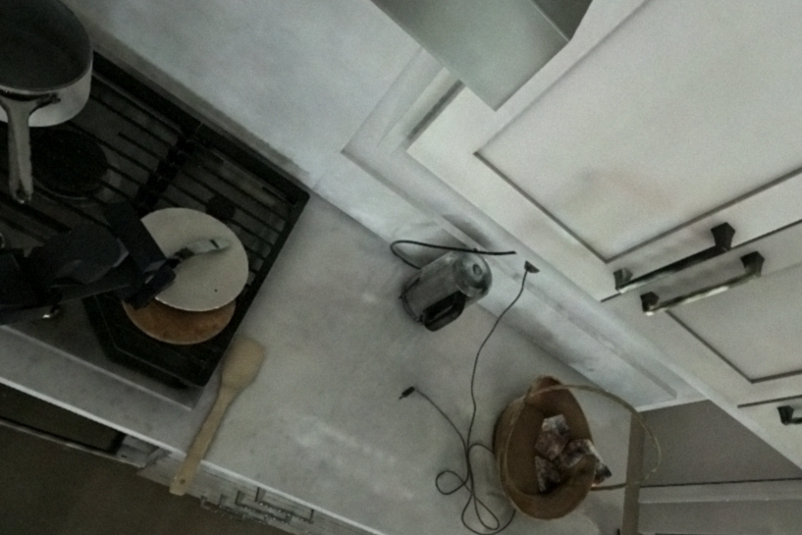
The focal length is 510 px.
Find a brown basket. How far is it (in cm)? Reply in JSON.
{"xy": [570, 491], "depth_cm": 124.3}
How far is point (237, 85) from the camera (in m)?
0.97
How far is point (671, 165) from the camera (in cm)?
53.6
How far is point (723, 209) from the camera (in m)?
0.56
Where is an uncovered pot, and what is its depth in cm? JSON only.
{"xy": [24, 77], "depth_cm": 83.9}
